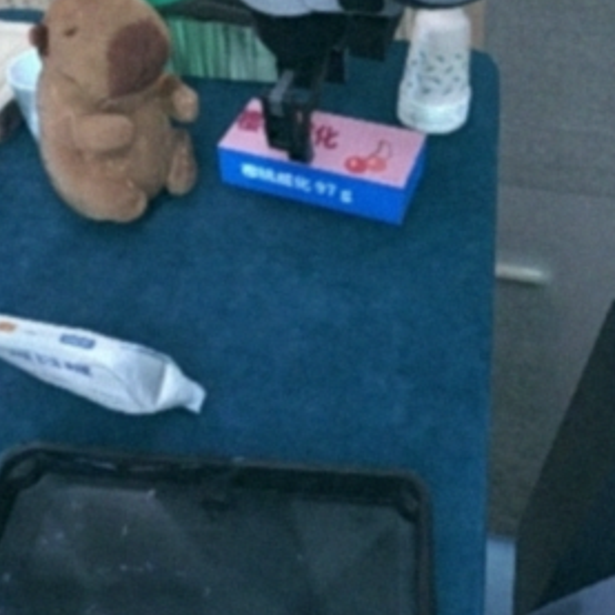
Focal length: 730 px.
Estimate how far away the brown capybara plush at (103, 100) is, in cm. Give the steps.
Real span ≈ 13.5 cm
Edges: (35, 106), (194, 92)
Span in pixels = sqrt((194 - 35)^2 + (106 - 92)^2) = 160 px
Depth = focal length * real span / span in pixels = 730 * 13.5 / 160 = 61.6 cm
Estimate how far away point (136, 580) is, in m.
0.443
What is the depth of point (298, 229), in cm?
66.4
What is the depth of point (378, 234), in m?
0.656
